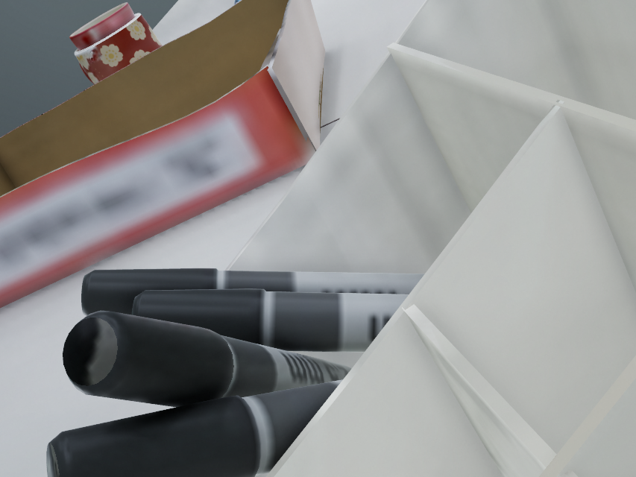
What's the range from the camera to the cardboard tray at [212, 130]?
Around 19.2in

What's the depth of the surface at [360, 114] in this frame?
Around 10.4in

Has the surface at [150, 365] got more than 3in of space between it and the camera? Answer yes or no.
Yes

Distance between the surface at [360, 114] and the surface at [150, 365] please
Around 5.2in

Next, the distance between the surface at [586, 364] and the cardboard tray at [212, 130].
Around 13.3in

How much is the distance from the surface at [546, 119] to the surface at [130, 10]?
Around 33.4in

What is the distance between the camera and the surface at [586, 364]?
Around 7.6in

Distance between the surface at [81, 349] and the surface at [432, 267] please
Around 2.9in

